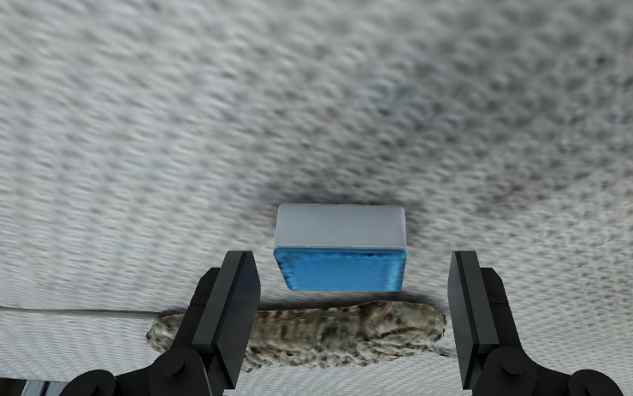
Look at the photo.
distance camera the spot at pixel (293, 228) The camera is 15.1 centimeters from the spot at pixel (293, 228).
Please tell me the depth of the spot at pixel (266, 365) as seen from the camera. It's about 24.3 centimeters away.
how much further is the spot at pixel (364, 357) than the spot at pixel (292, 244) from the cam The spot at pixel (364, 357) sits 8.0 centimeters further back.
